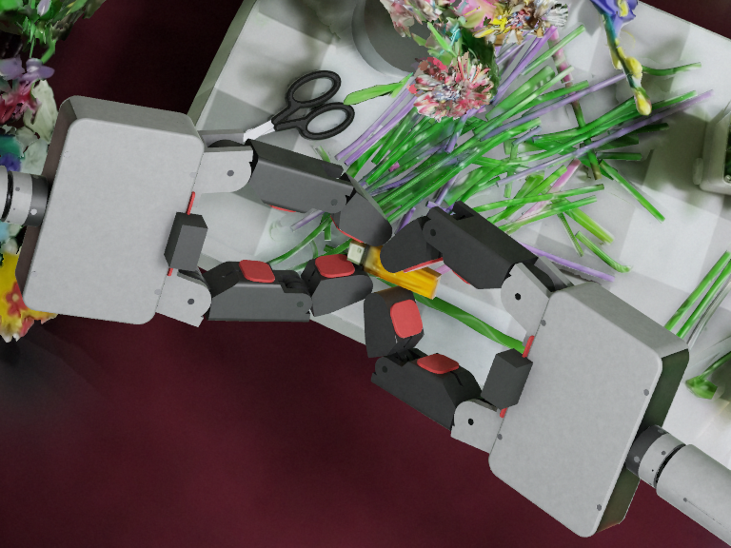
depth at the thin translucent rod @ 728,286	7.9 feet
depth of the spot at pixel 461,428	6.9 feet
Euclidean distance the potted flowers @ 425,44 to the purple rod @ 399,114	0.6 feet
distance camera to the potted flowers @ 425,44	7.0 feet
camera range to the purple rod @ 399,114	7.6 feet
